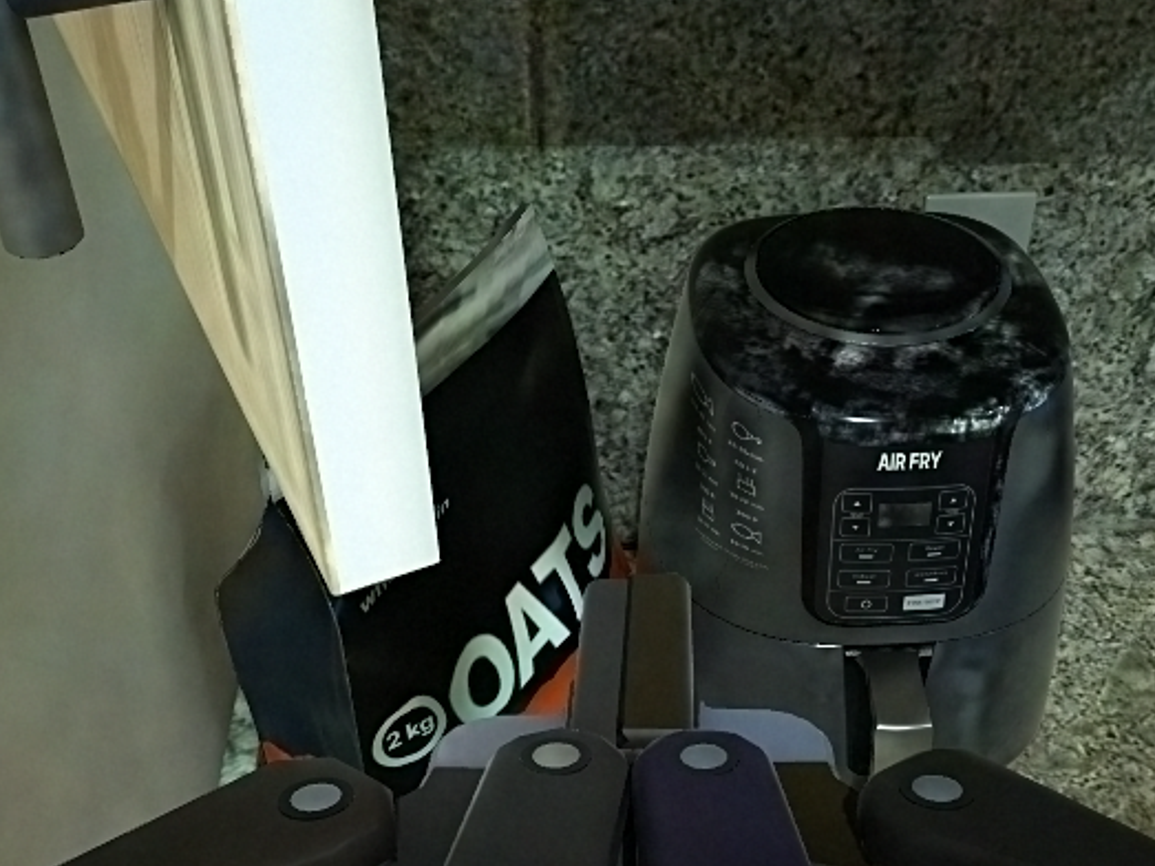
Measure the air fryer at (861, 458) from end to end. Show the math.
Actual span ≈ 25.6 cm
Opposite edges: (845, 644), (884, 207)
Apparent span = √((884 − 845)² + (644 − 207)²) = 439 px
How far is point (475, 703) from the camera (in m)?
0.80
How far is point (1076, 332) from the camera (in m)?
1.02
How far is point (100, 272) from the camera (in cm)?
63.5
